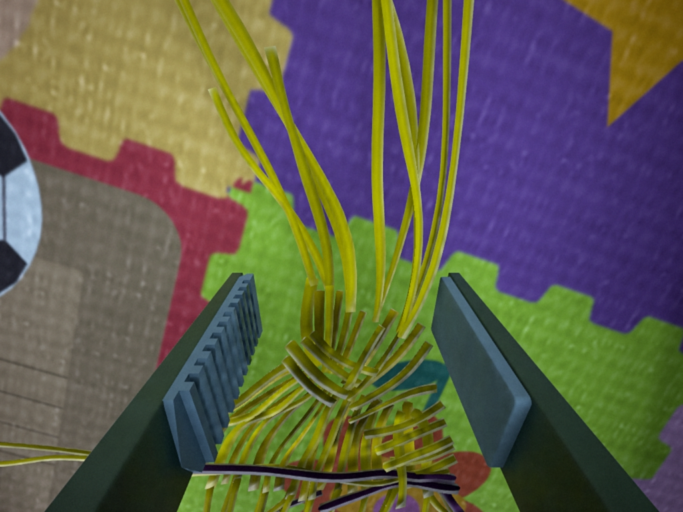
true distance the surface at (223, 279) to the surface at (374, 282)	3in
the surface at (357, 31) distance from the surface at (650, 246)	7in
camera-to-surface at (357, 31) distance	5in
